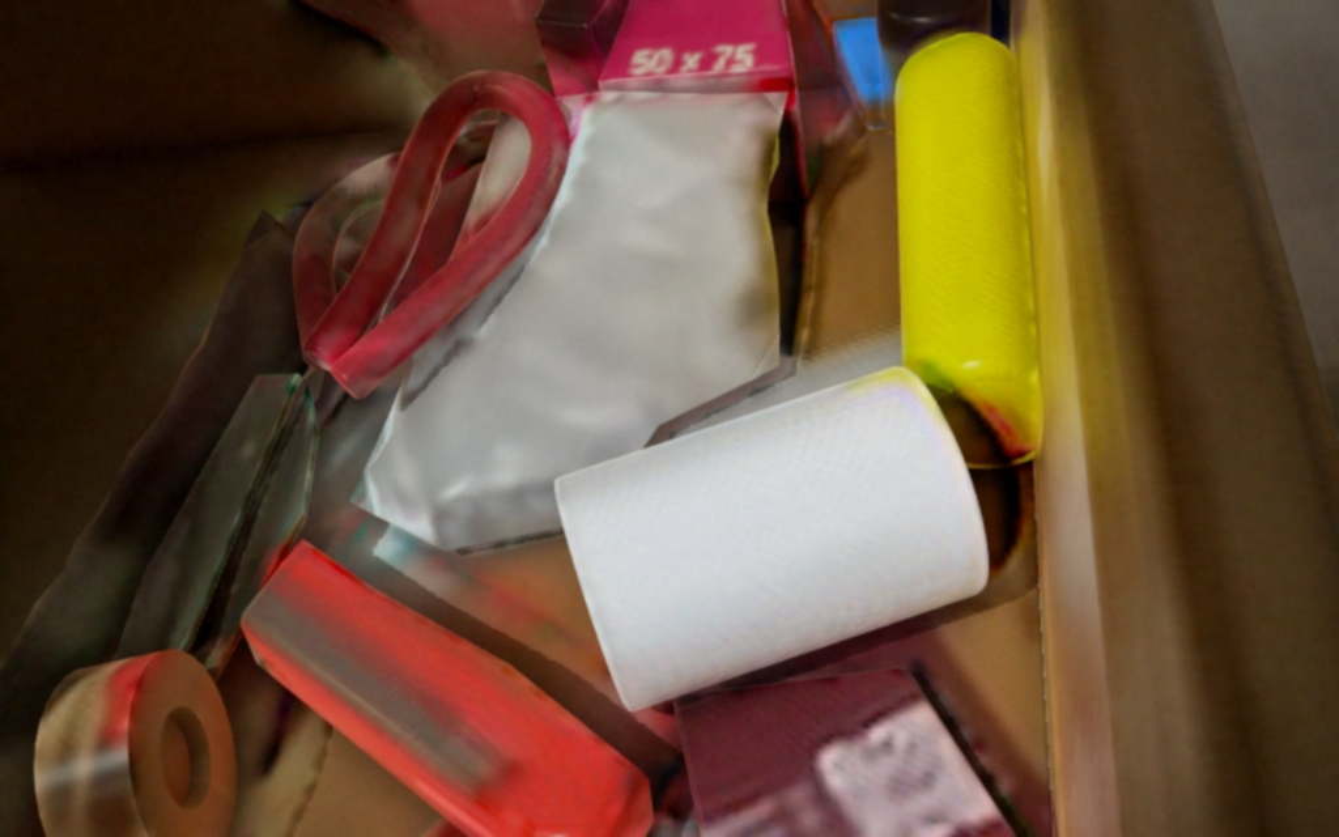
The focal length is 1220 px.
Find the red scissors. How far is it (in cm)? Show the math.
Position in the image: (331, 326)
Edge pixels: (299, 336), (558, 104)
Apparent size = √((558 − 299)² + (336 − 104)²) = 348 px
Physical size ≈ 7.4 cm
Distance = focal length × physical size ÷ apparent size = 1220 × 7.4 ÷ 348 = 25.9 cm
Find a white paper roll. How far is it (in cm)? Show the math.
Position in the image: (847, 542)
Edge pixels: (584, 598), (967, 470)
Apparent size = √((967 − 584)² + (598 − 470)²) = 404 px
Physical size ≈ 5.8 cm
Distance = focal length × physical size ÷ apparent size = 1220 × 5.8 ÷ 404 = 17.5 cm
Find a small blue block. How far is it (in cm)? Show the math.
Position in the image: (847, 34)
Edge pixels: (853, 19), (864, 124)
Apparent size = √((864 − 853)² + (124 − 19)²) = 106 px
Physical size ≈ 2.6 cm
Distance = focal length × physical size ÷ apparent size = 1220 × 2.6 ÷ 106 = 29.9 cm
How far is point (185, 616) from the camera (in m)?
0.208
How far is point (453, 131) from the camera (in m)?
0.269
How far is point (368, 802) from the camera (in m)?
0.197
